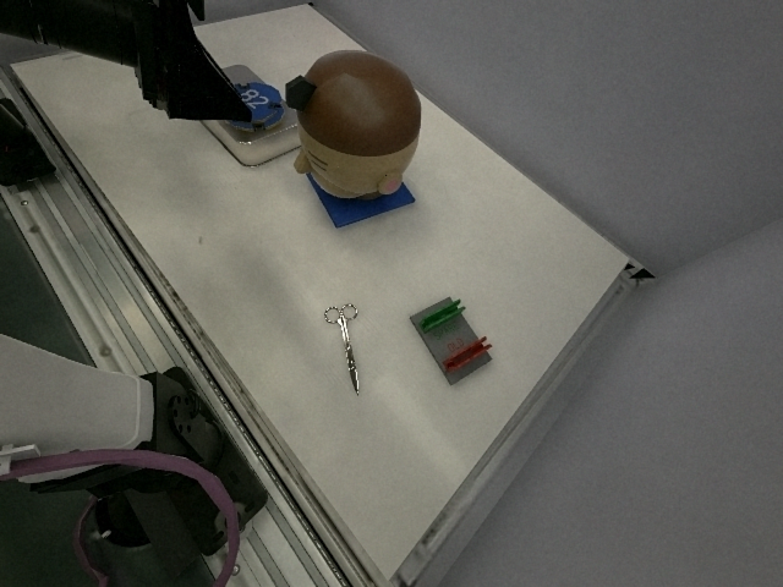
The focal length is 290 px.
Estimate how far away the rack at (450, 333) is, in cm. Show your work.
Real span ≈ 12.1 cm
Edge pixels: (433, 304), (474, 371)
Span in the image = √((474 − 433)² + (371 − 304)²) = 79 px
Distance = focal length × real span ÷ span in the image = 290 × 12.1 ÷ 79 = 44.4 cm
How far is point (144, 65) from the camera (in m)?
0.250
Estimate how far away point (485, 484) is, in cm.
38.8
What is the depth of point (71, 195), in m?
0.473
